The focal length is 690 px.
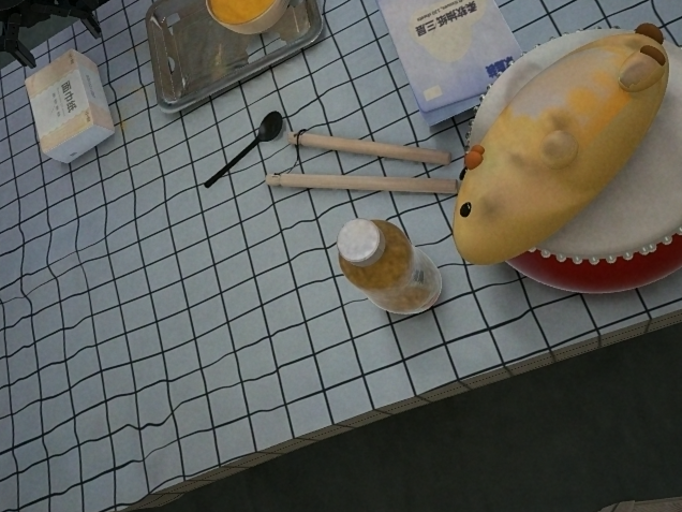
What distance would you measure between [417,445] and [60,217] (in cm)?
84.1

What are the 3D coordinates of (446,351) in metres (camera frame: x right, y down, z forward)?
(0.111, 0.100, 0.723)

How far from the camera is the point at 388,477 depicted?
1.43m

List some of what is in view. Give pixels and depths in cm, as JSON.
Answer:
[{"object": "yellow plush toy", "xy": [580, 90], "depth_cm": 49.4}, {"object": "black spoon", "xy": [273, 119], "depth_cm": 87.5}]

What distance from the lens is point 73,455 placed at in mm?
858

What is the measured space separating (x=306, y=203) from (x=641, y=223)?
395mm

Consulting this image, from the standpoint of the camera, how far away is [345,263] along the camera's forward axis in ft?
2.05

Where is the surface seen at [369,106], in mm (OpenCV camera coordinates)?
(34, -181, 837)

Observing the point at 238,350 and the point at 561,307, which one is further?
the point at 238,350

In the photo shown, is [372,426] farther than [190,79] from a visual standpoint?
Yes

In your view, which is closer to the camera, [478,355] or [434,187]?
[478,355]

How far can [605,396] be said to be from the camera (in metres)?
1.32

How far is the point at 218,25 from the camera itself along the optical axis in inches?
37.76

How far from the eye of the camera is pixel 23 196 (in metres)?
1.01

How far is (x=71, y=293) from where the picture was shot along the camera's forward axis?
3.047 ft

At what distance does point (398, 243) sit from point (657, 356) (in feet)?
2.95

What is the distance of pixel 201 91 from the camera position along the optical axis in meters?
0.92

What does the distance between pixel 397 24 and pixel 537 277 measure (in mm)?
313
